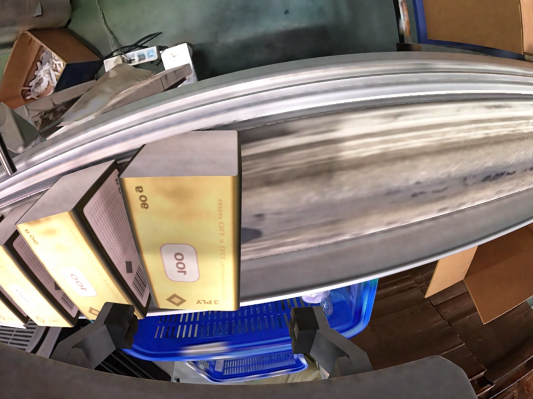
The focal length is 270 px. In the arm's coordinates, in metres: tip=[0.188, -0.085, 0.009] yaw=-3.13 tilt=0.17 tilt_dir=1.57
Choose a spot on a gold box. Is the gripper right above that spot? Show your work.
Gold box: at (197, 182)
Going straight down, the gripper lands at: (216, 250)
Error right in the image ≈ -0.008 m
Error up in the image ≈ 0.048 m
Image right, in the arm's axes = (cos(yaw), sin(yaw)) = (cos(-3.13), sin(-3.13)) = (-1.000, -0.012)
Image up, in the arm's axes = (-sin(yaw), cos(yaw)) = (0.012, -1.000)
Move = error right · image right + error up · image up = -0.008 · (-1.000, -0.012) + 0.048 · (0.012, -1.000) = (0.009, -0.048) m
Target = tip + move = (0.188, -0.085) + (0.009, -0.048) = (0.197, -0.133) m
Length of the move = √(0.009² + (-0.048)²) = 0.049 m
Lined up (within 0.02 m)? 0.049 ≥ 0.02, so no
